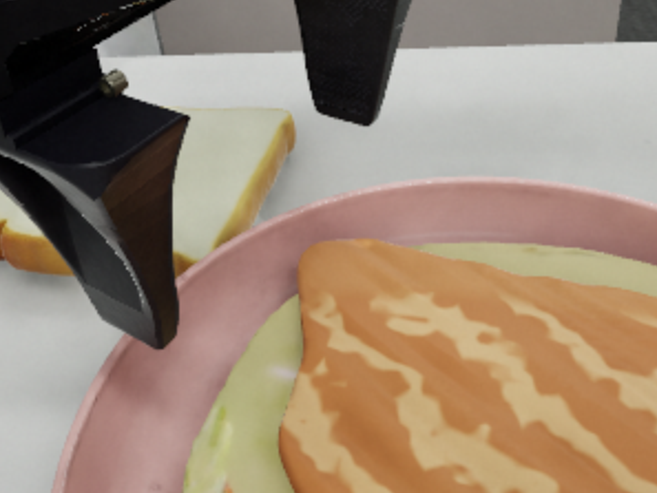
<question>What's the range from the camera to pixel column 372, row 14?</question>
<answer>Approximately 0.217 meters.</answer>
<question>Estimate how far from the lens pixel column 627, row 76 is.</question>
<answer>Approximately 0.376 meters.</answer>
<question>Give me the range from the camera to pixel column 390, row 120.</question>
<answer>Approximately 0.363 meters.</answer>
